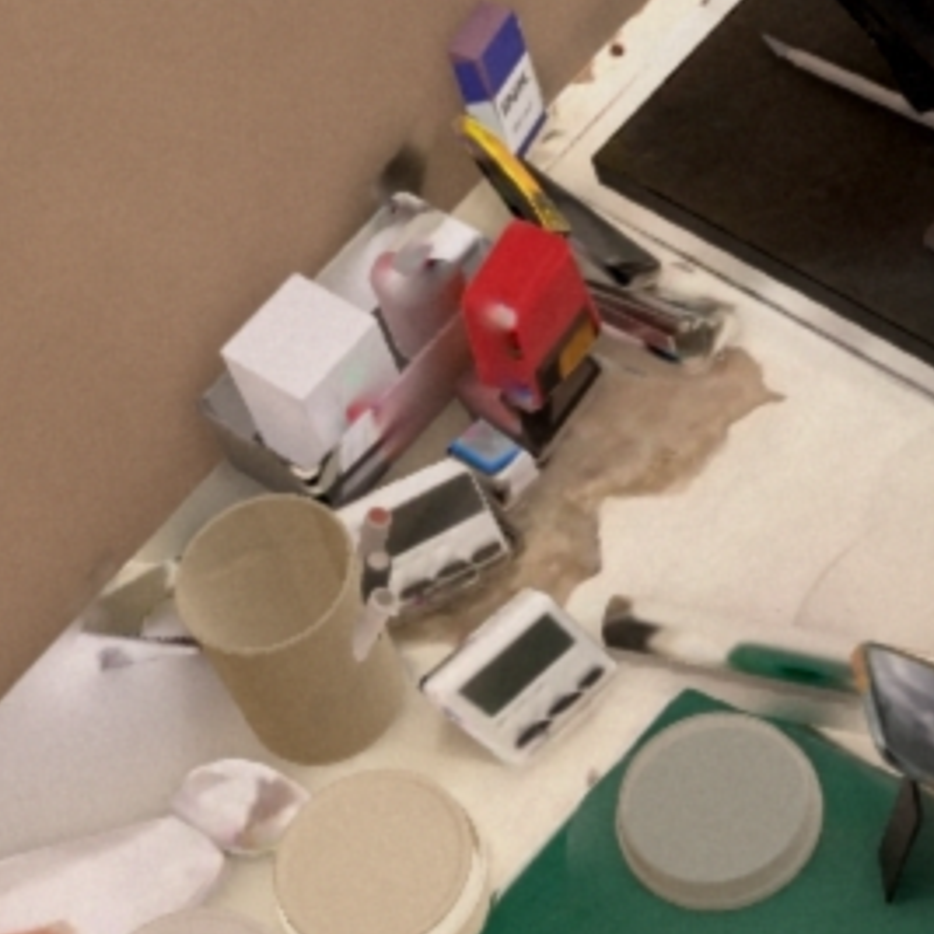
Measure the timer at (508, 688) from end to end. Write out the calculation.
Physical span: about 7.4 cm
Opposite edges: (467, 730), (575, 623)
Span in the image = sqrt((575 - 467)^2 + (730 - 623)^2) = 152 px
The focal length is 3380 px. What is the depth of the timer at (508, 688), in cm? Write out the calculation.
Distance from the camera = focal length * physical span / span in the image = 3380 * 7.4 / 152 = 164.6 cm
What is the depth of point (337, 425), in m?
1.748
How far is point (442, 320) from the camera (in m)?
1.780
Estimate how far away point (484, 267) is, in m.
1.711
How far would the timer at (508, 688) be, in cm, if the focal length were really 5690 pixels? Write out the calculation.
Distance from the camera = focal length * physical span / span in the image = 5690 * 7.4 / 152 = 277.0 cm
